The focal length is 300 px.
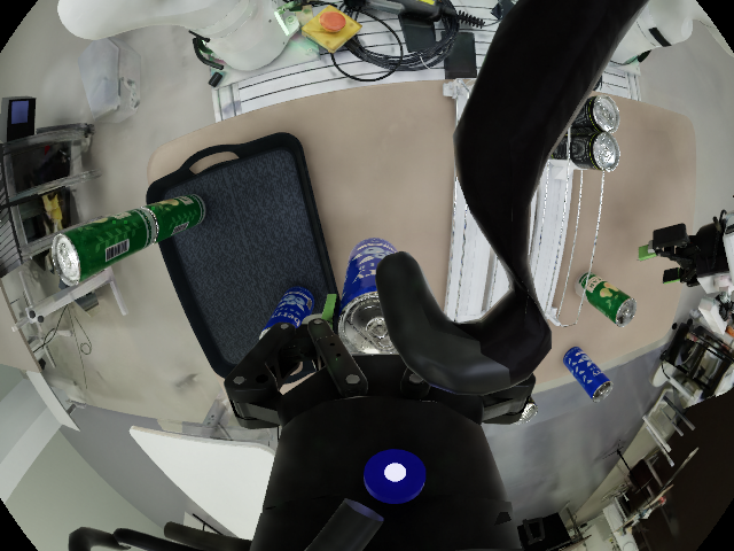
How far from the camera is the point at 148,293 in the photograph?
59.25 inches

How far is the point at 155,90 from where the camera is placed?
1063mm

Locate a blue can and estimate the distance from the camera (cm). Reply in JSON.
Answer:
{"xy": [594, 387], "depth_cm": 41.1}

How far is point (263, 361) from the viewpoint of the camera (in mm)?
128

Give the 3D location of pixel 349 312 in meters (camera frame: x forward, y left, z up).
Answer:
(0.179, 0.011, -0.023)

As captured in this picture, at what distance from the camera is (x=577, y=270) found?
45.9 cm

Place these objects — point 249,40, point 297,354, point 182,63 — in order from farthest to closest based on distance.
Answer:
point 182,63 → point 249,40 → point 297,354

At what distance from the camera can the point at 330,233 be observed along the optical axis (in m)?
0.440

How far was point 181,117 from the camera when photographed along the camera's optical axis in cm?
113.6

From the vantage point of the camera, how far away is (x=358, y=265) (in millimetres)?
223

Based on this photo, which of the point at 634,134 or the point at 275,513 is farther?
the point at 634,134

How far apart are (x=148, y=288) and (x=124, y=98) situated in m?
1.131

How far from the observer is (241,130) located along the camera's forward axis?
38.0 centimetres

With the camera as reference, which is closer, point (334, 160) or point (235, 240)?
point (334, 160)

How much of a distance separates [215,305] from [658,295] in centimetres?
100.4

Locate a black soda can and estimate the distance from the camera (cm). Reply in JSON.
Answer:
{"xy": [596, 153], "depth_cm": 27.2}

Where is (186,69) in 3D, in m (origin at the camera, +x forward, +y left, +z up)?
(1.038, 0.911, 1.038)

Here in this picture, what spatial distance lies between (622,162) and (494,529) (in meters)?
0.625

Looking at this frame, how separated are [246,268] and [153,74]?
153.5 cm

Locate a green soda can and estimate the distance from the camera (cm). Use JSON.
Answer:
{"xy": [96, 250], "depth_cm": 19.7}
